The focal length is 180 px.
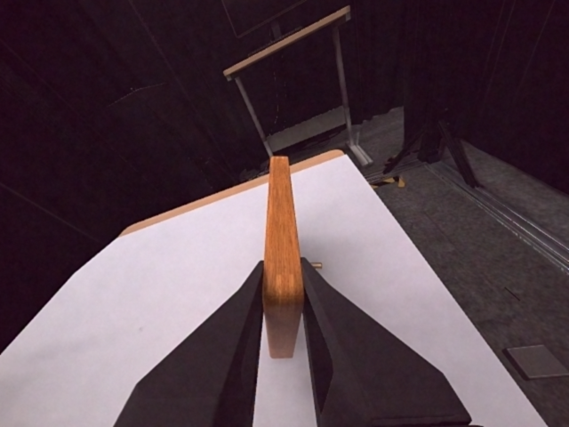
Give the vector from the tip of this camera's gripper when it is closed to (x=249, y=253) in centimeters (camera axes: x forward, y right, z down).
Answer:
(20.1, -5.9, 3.5)

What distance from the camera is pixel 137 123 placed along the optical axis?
144.3cm

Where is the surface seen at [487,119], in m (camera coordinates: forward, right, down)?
(1.129, 1.269, -0.586)

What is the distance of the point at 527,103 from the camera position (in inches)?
35.50

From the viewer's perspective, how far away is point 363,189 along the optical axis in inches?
12.72

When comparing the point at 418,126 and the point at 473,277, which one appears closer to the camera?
the point at 473,277

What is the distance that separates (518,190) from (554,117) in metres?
0.344

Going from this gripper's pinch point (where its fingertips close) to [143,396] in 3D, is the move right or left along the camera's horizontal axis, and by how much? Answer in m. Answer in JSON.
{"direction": "left", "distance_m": 0.026}

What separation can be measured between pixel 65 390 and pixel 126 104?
1.769 m

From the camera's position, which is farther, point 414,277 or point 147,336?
point 147,336

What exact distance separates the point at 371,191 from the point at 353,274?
0.157m

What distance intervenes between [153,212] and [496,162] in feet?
8.162

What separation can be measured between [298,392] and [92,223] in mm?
1966

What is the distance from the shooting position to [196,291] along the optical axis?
0.965ft

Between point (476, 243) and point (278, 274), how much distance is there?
3.915 feet

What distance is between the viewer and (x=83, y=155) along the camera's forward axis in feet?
3.885

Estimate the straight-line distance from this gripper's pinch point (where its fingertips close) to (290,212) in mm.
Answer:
41

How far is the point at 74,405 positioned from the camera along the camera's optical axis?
233 millimetres

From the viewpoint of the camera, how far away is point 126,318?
0.307m

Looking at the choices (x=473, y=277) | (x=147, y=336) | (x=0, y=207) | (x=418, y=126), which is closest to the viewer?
(x=147, y=336)

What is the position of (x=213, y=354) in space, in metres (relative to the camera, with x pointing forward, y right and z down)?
(0.045, -0.018, 0.035)

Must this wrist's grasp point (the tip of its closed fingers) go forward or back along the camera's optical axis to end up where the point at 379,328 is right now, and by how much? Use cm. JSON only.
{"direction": "back", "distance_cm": 6.2}

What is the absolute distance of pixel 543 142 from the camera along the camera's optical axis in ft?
2.956

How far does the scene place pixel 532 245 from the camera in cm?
74.9

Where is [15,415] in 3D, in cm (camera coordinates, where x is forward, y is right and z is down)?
(25.3, -37.6, 28.3)

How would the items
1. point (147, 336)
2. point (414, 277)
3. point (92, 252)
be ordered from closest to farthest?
point (414, 277)
point (147, 336)
point (92, 252)

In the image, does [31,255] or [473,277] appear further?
[31,255]
